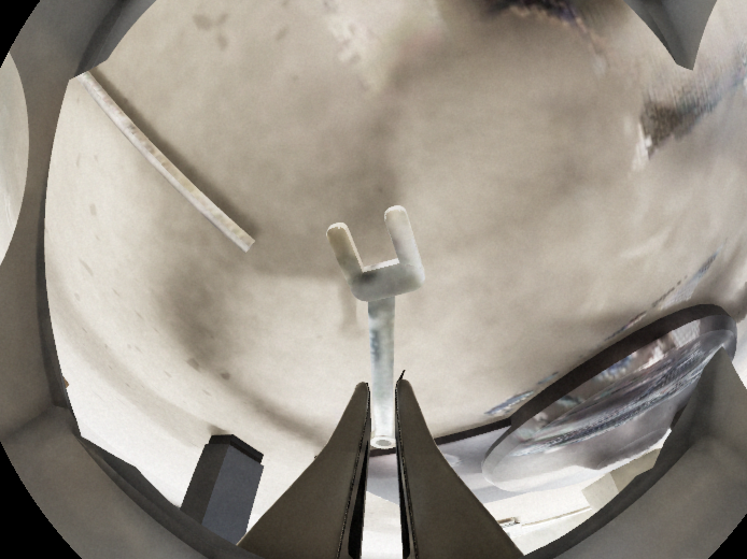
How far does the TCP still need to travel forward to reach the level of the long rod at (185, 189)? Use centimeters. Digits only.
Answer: 4.3
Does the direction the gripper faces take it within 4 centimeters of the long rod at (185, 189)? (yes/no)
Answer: no
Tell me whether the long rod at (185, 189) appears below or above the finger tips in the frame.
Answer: above
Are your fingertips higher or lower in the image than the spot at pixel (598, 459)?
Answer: higher
